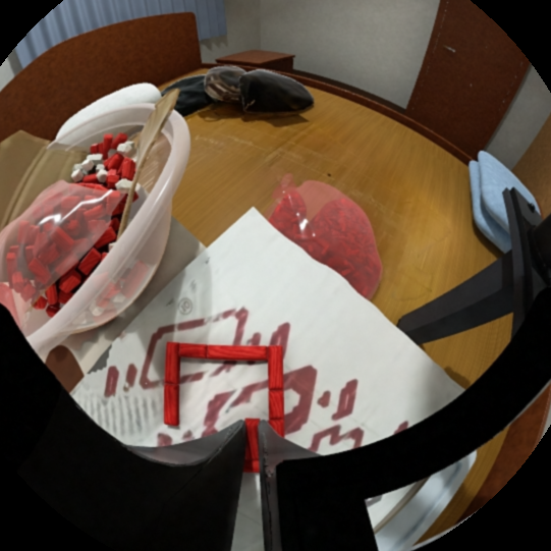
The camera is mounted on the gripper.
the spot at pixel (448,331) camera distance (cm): 30
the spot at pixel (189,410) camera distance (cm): 10
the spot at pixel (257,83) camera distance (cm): 68
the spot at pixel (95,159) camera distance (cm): 12
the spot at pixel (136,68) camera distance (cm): 81
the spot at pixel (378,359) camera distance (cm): 11
